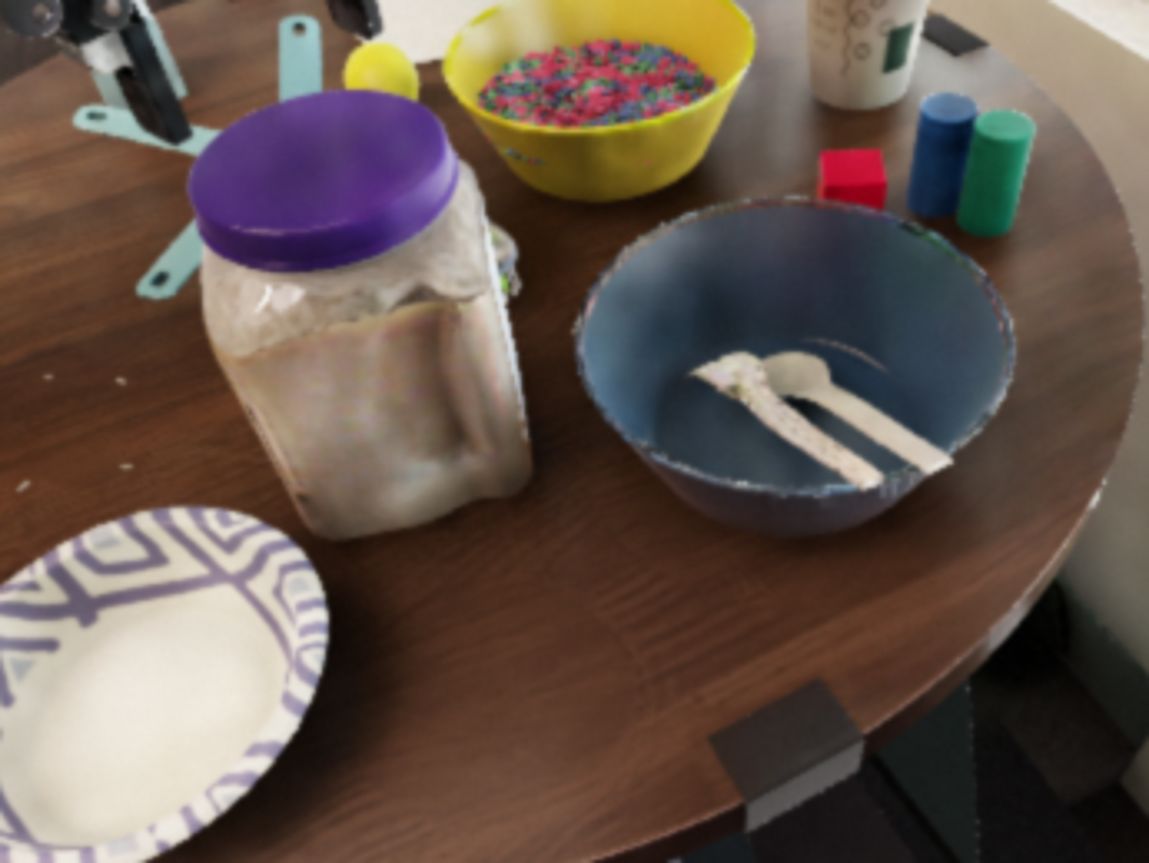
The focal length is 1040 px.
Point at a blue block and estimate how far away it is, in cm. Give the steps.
Location: (944, 134)
Opposite edges: (928, 215), (953, 93)
Size in pixels = √((953 - 928)² + (215 - 93)²) = 125 px
True size ≈ 6.2 cm
Depth = focal length × true size / size in pixels = 1040 × 6.2 / 125 = 51.6 cm
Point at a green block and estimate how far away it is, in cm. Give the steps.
Location: (987, 204)
Opposite edges: (981, 235), (1008, 109)
Size in pixels = √((1008 - 981)² + (235 - 109)²) = 129 px
True size ≈ 6.3 cm
Depth = focal length × true size / size in pixels = 1040 × 6.3 / 129 = 50.8 cm
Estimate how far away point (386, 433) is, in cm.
39.8
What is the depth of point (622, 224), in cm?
57.9
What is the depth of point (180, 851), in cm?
35.9
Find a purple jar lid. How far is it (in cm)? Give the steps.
Location: (380, 170)
Opposite edges: (196, 212), (450, 148)
Size in pixels = √((450 - 196)² + (212 - 148)²) = 262 px
True size ≈ 8.7 cm
Depth = focal length × true size / size in pixels = 1040 × 8.7 / 262 = 34.5 cm
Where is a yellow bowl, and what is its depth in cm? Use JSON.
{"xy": [582, 18], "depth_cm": 64.5}
